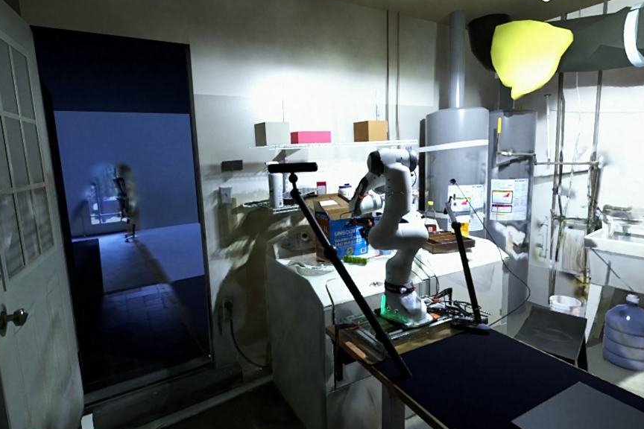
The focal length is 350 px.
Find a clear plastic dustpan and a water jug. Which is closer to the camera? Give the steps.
Clear plastic dustpan: pixel (304, 272), depth ≈ 180.0 cm
Water jug: pixel (625, 350), depth ≈ 234.9 cm
Compare the depths: 180.0 < 234.9
Closer to the camera: clear plastic dustpan
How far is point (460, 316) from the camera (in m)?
1.482
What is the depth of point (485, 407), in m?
1.014
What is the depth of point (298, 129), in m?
2.475
